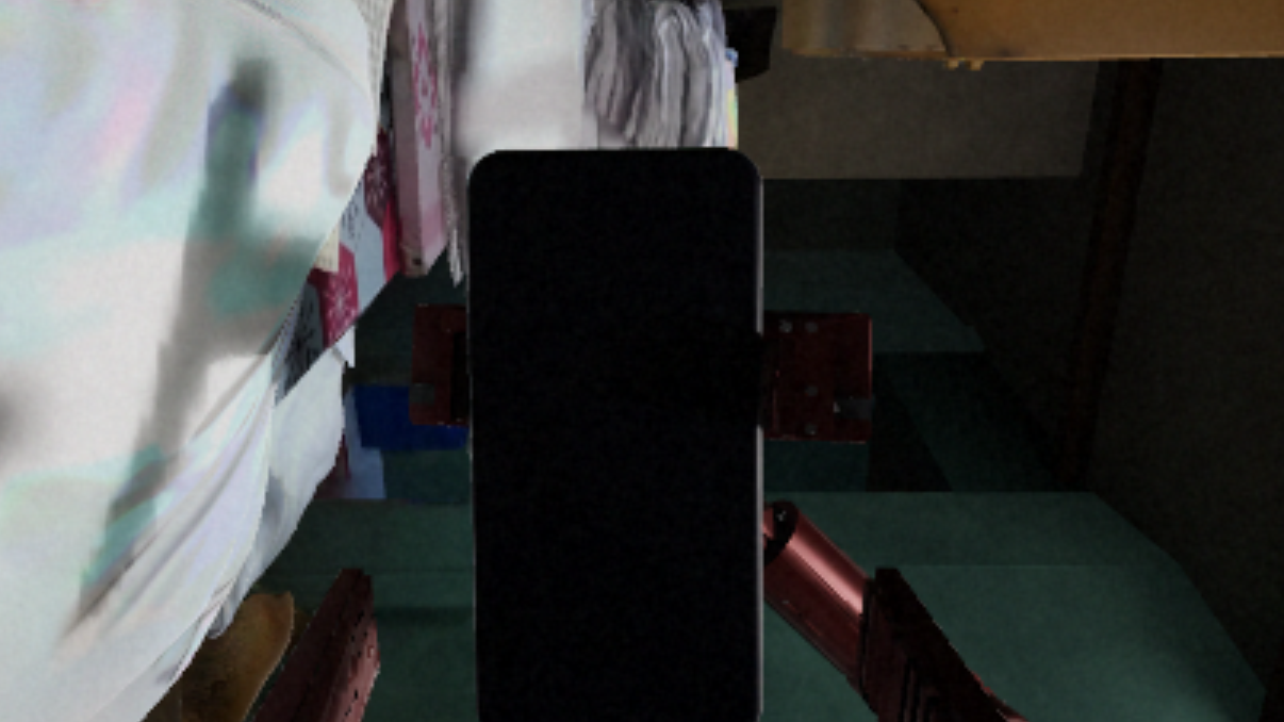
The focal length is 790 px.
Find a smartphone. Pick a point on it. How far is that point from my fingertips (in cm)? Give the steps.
Where the fingertips would meet: at (619, 620), depth ≈ 15.1 cm
Smartphone: at (669, 570), depth ≈ 19.3 cm
Ahead = object depth − fingertip depth = 19.3 − 15.1 = 4.2 cm
Right of the fingertips ≈ 1.4 cm
Down from the fingertips ≈ 0.6 cm
Straight-line distance = √(ahead² + right² + down²) = √(4.2² + 1.4² + 0.6²) = 4.5 cm
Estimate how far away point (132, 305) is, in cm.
19.5
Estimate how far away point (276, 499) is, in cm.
77.8
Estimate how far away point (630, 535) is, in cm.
19.2
